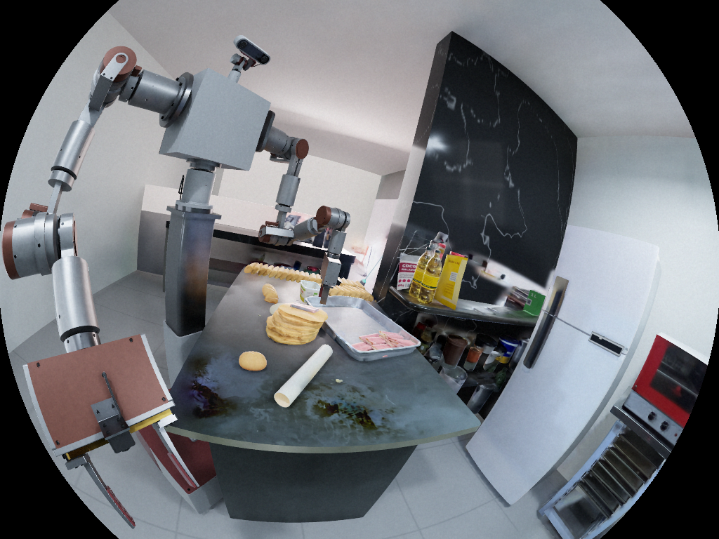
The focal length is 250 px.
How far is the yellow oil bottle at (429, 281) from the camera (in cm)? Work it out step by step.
Actual size ≈ 24.5 cm
Edge pixels: (424, 303), (437, 254)
Size in the image = √((437 − 424)² + (303 − 254)²) = 51 px
Distance from the camera = focal length × actual size ÷ size in the image = 250 × 24.5 ÷ 51 = 120.1 cm
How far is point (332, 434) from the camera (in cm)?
45.1
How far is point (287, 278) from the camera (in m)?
1.39
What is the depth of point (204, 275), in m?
0.73
